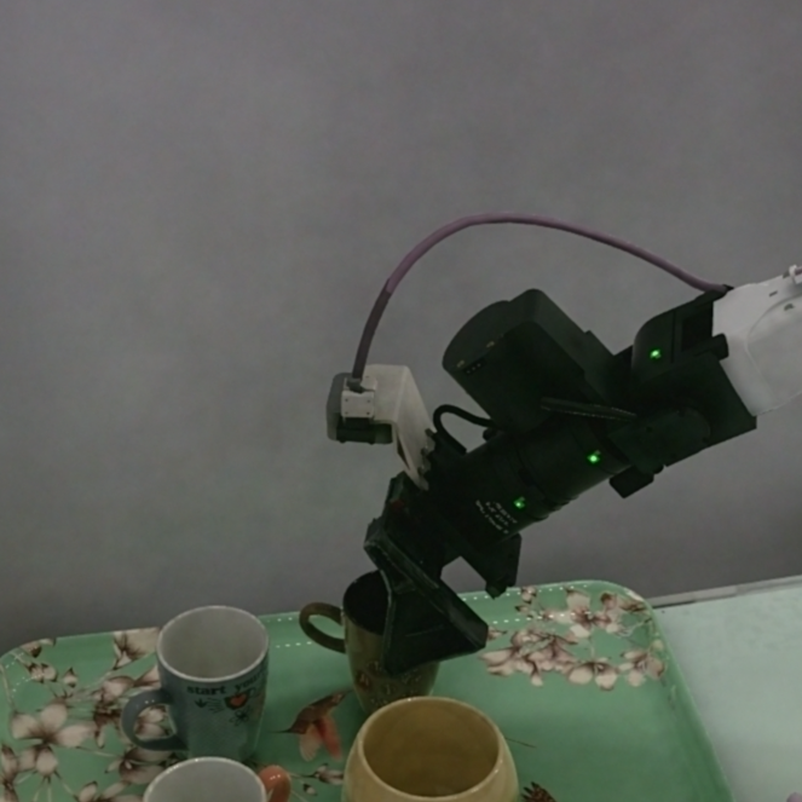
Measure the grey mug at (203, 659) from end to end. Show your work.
True size ≈ 9.3 cm
Edges: (183, 753), (215, 606)
Apparent size = √((215 − 183)² + (753 − 606)²) = 150 px
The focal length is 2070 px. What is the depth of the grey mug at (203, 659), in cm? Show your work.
Distance = focal length × true size / apparent size = 2070 × 9.3 / 150 = 128.3 cm
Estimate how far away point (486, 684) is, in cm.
137.6
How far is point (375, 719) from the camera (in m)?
1.220
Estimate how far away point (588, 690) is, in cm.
137.4
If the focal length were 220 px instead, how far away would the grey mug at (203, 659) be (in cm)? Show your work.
Distance = focal length × true size / apparent size = 220 × 9.3 / 150 = 13.6 cm
